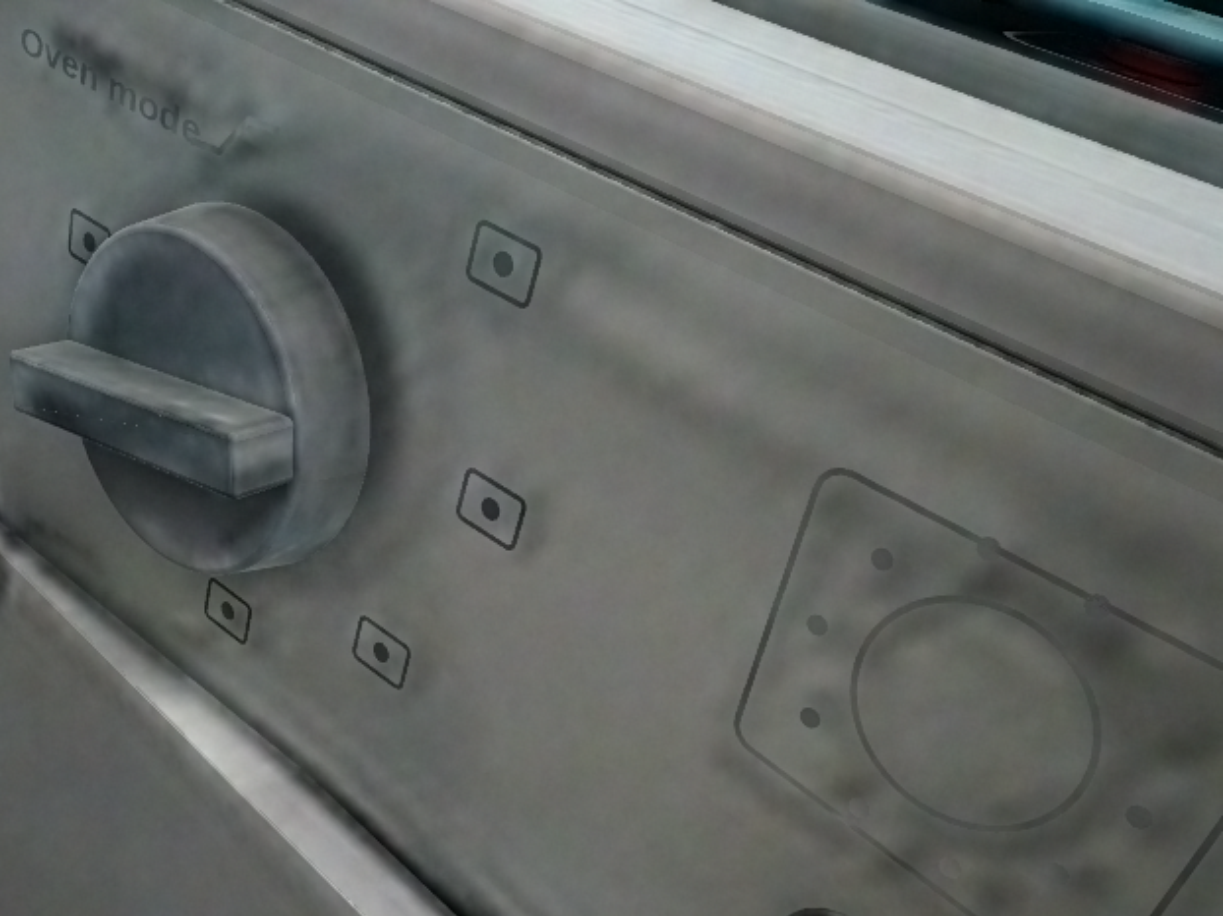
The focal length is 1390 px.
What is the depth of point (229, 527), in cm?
16.0
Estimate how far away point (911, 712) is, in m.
0.12
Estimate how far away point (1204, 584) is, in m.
0.10
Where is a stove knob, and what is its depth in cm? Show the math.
Location: (168, 354)
Edge pixels: (91, 257), (345, 521)
Span in pixels = sqrt((345 - 91)**2 + (521 - 257)**2) = 366 px
Physical span ~ 4.3 cm
Depth = focal length * physical span / span in pixels = 1390 * 4.3 / 366 = 16.3 cm
